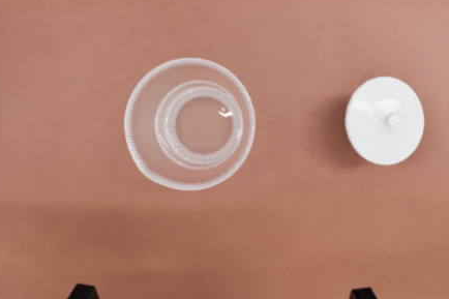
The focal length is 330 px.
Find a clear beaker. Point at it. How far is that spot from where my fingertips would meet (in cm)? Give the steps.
Where the fingertips would meet: pixel (224, 293), depth ≈ 11.2 cm
Clear beaker: pixel (190, 106), depth ≈ 18.5 cm
Forward = object depth − fingertip depth = 18.5 − 11.2 = 7.3 cm
Right of the fingertips ≈ -2.1 cm
Down from the fingertips ≈ -7.4 cm
Straight-line distance = √(forward² + right² + down²) = √(7.3² + (-2.1)² + (-7.4)²) = 10.6 cm
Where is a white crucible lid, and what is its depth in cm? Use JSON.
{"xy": [399, 113], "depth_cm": 17.1}
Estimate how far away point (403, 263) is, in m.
0.21
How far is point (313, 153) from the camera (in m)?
0.21
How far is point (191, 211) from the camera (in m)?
0.21
